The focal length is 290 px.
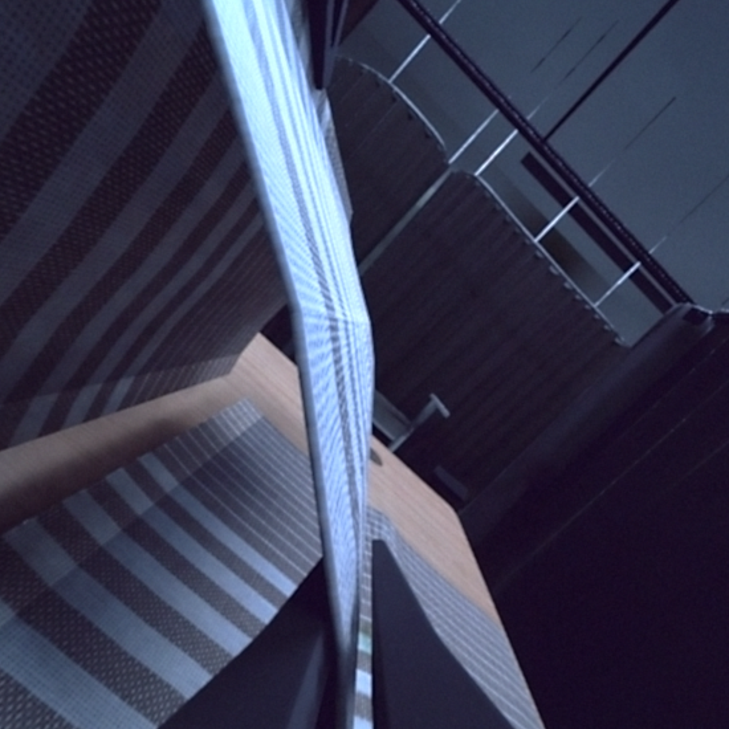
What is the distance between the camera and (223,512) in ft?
0.714

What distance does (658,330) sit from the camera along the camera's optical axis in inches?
54.42

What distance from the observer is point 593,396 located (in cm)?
143.2

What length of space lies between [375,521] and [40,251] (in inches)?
13.91

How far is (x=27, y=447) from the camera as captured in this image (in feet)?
0.553

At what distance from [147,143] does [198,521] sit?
0.685ft

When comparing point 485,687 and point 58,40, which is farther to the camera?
point 485,687

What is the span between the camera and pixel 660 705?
2.846ft

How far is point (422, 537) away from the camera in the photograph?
43.1 cm

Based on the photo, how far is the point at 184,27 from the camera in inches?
3.14

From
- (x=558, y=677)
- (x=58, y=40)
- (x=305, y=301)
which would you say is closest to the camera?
(x=305, y=301)

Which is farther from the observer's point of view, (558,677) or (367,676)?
(558,677)

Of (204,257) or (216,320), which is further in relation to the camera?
(216,320)

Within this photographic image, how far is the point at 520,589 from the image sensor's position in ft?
4.257

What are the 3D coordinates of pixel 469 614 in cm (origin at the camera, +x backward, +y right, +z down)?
(-35.3, 12.9, 30.1)

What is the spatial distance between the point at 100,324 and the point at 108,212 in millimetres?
63

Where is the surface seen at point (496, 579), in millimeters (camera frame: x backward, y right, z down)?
(-1469, 675, 1087)

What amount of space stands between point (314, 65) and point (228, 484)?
27.3 cm

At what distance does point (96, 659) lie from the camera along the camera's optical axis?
0.410ft

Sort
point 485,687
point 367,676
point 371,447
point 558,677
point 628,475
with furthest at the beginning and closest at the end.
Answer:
point 628,475
point 558,677
point 371,447
point 485,687
point 367,676

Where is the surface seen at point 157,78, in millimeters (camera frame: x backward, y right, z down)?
(-83, -60, -84)

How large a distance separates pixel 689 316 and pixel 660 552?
3.284ft

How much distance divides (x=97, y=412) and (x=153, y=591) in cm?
10.8
